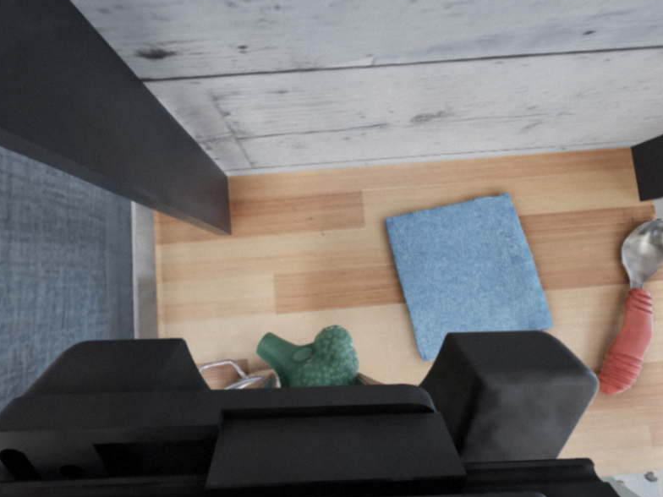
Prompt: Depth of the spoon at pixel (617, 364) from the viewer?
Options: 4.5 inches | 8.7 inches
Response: 8.7 inches

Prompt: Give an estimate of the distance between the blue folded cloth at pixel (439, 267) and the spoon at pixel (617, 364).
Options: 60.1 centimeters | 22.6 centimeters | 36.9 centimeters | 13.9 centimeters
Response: 13.9 centimeters

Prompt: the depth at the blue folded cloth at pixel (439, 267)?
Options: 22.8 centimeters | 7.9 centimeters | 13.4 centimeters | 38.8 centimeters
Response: 22.8 centimeters

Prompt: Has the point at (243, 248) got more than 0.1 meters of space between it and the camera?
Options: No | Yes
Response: Yes

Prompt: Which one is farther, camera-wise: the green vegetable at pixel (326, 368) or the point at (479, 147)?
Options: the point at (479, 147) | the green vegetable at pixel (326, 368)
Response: the point at (479, 147)

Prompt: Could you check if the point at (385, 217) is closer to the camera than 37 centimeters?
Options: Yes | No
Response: Yes

